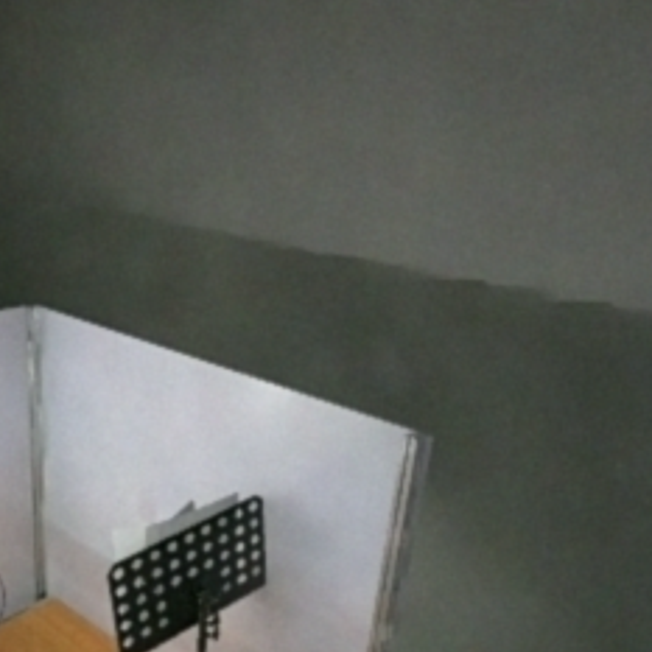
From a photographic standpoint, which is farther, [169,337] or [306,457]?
[169,337]

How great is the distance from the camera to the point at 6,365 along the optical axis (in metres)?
2.056

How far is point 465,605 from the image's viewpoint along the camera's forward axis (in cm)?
272.6

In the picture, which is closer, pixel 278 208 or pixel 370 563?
pixel 370 563

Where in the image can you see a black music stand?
[188, 608]

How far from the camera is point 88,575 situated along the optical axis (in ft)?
7.121

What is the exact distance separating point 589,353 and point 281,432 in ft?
3.693

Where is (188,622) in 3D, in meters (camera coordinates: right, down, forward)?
(-0.292, 0.642, 1.575)

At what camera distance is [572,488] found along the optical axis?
2461mm

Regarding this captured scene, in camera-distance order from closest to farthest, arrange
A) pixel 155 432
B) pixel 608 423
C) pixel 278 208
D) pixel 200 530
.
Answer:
1. pixel 200 530
2. pixel 155 432
3. pixel 608 423
4. pixel 278 208

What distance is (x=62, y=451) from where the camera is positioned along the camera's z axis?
213.9cm

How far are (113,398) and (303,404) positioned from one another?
0.625 m

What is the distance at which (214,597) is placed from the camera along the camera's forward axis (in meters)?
1.543

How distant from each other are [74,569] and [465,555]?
4.400 feet

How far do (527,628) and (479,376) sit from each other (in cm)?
86.5

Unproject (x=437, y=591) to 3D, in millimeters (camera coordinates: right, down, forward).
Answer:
(402, 967, 2782)

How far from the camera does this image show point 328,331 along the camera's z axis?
9.471 ft

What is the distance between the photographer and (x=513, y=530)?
8.488 ft
